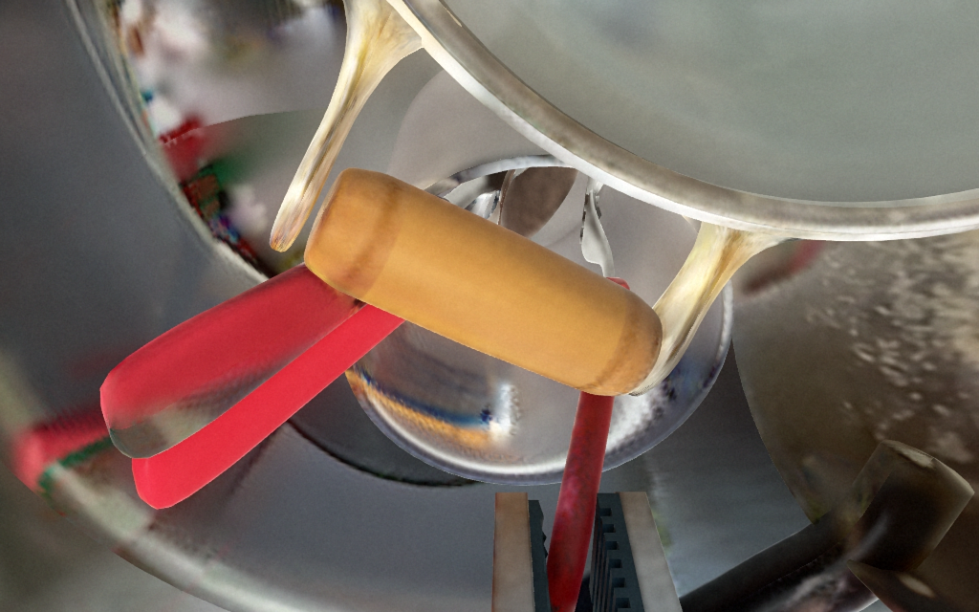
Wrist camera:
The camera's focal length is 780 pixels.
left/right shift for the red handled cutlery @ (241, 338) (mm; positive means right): -57
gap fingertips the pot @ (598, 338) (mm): 39
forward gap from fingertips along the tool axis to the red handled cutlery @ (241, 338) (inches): 0.2
